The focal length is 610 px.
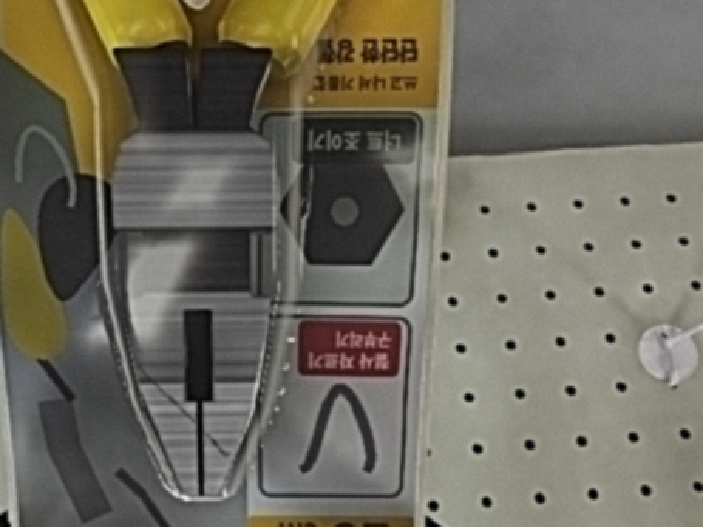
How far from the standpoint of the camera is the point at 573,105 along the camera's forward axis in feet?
1.631

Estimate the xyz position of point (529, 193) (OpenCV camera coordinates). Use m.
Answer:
(0.102, -0.033, 0.419)

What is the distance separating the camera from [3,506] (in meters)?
0.279

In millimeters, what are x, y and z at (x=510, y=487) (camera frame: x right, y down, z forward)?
(84, 126, 334)

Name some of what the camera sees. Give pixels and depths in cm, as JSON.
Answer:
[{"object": "yellow pliers", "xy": [280, 365], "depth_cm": 9.4}]

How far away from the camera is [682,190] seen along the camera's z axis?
43.8cm

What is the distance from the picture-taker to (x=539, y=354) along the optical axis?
14.65 inches

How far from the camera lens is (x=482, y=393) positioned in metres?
0.355

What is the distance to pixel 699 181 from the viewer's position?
0.444 m

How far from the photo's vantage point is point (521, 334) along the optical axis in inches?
14.79

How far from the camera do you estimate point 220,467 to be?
83 millimetres
